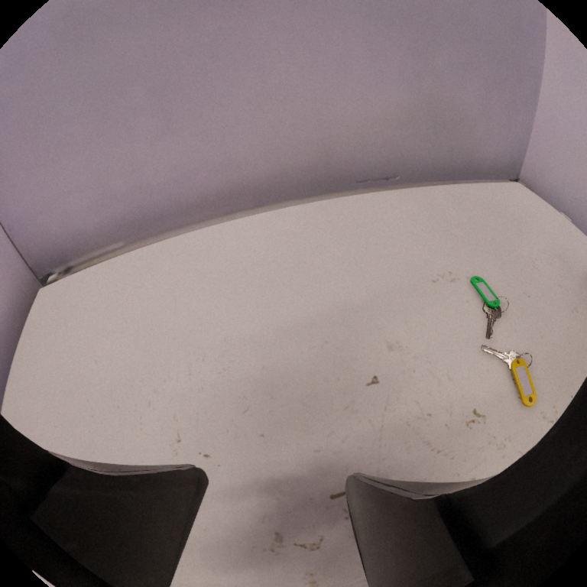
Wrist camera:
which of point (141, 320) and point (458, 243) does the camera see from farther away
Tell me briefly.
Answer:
The more distant is point (458, 243).
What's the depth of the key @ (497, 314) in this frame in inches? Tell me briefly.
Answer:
Its depth is about 8.7 inches.
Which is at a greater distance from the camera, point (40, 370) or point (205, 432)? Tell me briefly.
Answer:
Point (40, 370) lies farther out.
